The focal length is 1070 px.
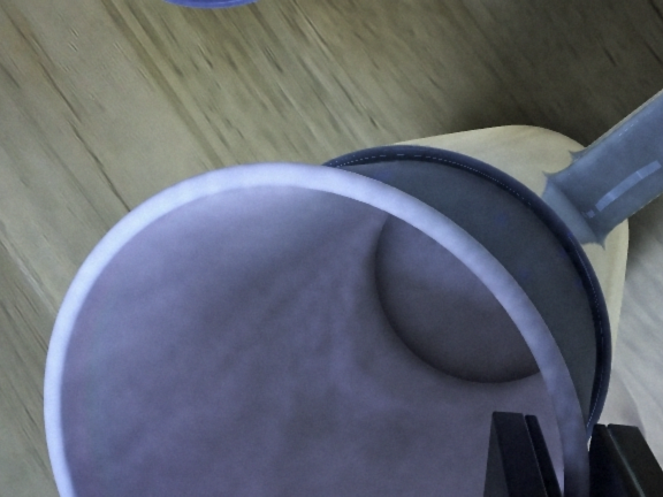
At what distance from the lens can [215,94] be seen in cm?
36.9

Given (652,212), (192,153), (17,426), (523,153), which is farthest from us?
(17,426)

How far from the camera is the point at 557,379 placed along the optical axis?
0.149 metres

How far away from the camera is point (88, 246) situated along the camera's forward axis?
0.400m

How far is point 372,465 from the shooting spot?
9.67 inches

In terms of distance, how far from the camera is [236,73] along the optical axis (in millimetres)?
365

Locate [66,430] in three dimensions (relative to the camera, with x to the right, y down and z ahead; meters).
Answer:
(-0.046, 0.031, 0.184)

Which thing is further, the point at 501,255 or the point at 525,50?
the point at 525,50

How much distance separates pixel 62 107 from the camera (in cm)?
39.2

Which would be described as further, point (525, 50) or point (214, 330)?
point (525, 50)

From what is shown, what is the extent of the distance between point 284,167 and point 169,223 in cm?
2.8

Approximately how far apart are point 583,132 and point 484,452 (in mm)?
123

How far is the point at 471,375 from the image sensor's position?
0.292 m

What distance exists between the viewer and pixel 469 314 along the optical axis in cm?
28.8

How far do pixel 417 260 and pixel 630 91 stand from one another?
0.293 ft

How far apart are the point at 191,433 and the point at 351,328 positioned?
75mm

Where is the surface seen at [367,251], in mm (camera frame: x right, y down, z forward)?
(10, 1, 289)
